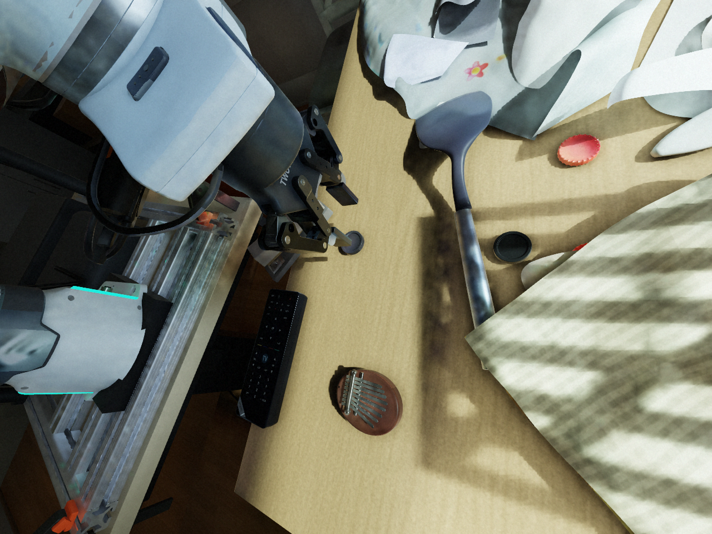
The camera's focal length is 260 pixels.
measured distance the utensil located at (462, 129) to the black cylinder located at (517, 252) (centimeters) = 14.7
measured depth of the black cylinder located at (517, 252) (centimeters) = 25.1
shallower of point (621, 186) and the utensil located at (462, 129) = point (621, 186)
